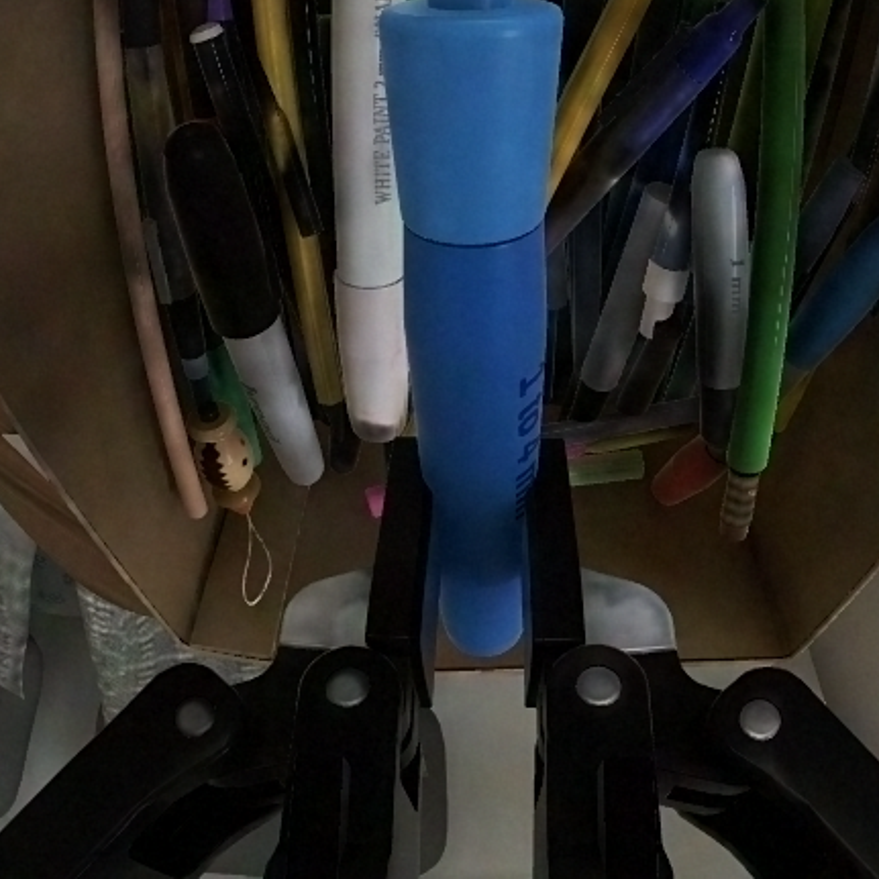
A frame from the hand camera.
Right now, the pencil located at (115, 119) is 109 millimeters from the gripper tips.
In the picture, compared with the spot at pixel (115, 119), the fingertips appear lower.
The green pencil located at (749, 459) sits 77 millimeters from the gripper's fingertips.
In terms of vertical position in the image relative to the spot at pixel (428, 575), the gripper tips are further up.
